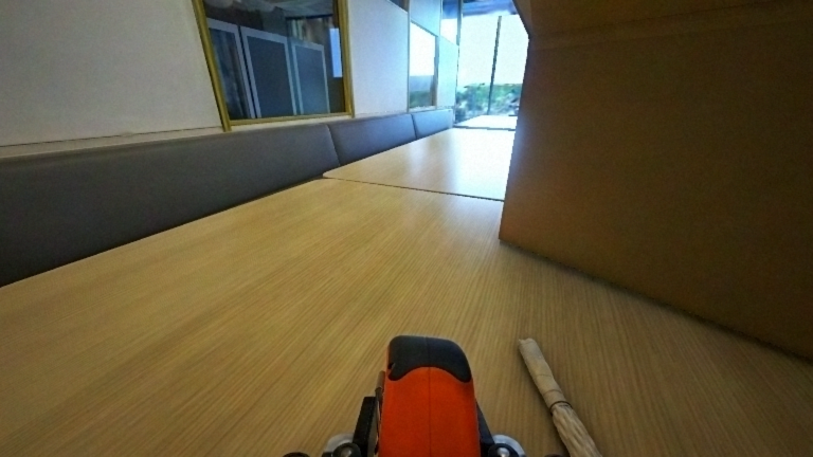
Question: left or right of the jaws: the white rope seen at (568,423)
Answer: right

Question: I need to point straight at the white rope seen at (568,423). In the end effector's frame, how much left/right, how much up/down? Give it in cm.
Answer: 9.5cm right, 2.0cm down

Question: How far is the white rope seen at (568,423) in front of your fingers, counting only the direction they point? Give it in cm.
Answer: 1.9cm

